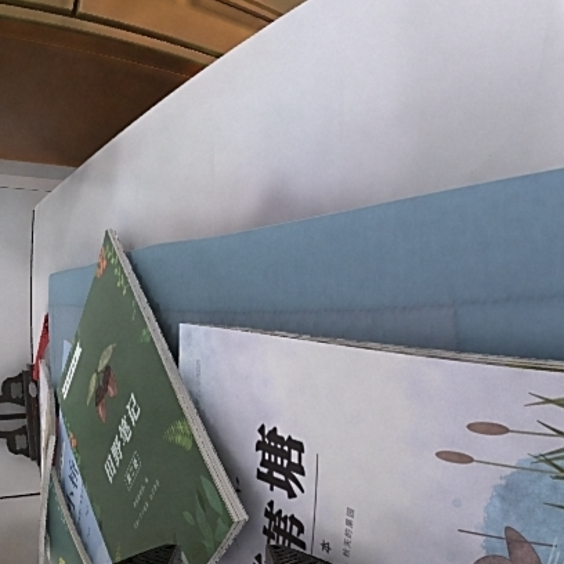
Prompt: In order to align with the spot at pixel (127, 136), should the arm translate left or right?
Response: Left.

Prompt: depth of the green book at (127, 357)
Response: 9.7 in.

Prompt: Sideways, where's the green book at (127, 357) compared to the fingertips?
Response: 2.2 in to the left.

Prompt: The spot at pixel (275, 245) sideways from the fingers: how far?
Response: 0.8 in to the right.

Prompt: How far ahead of the fingertips, along the approach axis, is the spot at pixel (212, 126)?
Response: 2.8 in.

Prompt: Quick check: fingertips to the spot at pixel (275, 245), along the approach axis, how far?
Response: 0.8 in.

Prompt: Approach-axis distance from fingertips to the spot at pixel (127, 136), please.
Response: 6.6 in.

